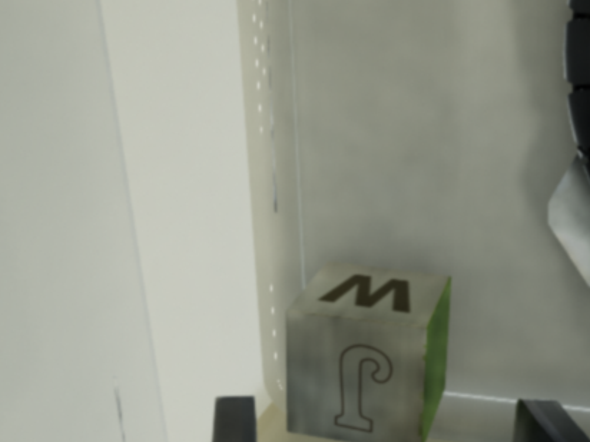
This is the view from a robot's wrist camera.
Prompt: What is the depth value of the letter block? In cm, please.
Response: It's 18.3 cm away.

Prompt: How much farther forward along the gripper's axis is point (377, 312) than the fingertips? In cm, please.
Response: Around 1.8 cm forward.

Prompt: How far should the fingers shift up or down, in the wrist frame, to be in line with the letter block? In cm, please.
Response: 0.5 cm up in the wrist view.

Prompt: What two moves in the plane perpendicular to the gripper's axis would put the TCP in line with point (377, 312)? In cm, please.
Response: It's 0.2 cm right and 2.0 cm up.

